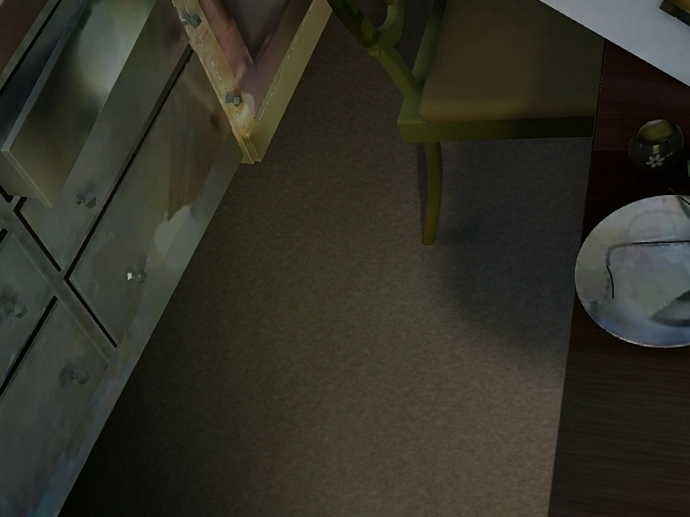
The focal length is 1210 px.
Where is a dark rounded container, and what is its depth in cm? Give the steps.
Position in the image: (665, 144)
Edges: (629, 145), (683, 145)
Apparent size = 683 - 629 = 54 px
True size ≈ 6.8 cm
Distance = focal length · true size / apparent size = 1210 · 6.8 / 54 = 152.4 cm
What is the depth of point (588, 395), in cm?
141.7
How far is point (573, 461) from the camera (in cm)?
137.5
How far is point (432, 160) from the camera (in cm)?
234.9
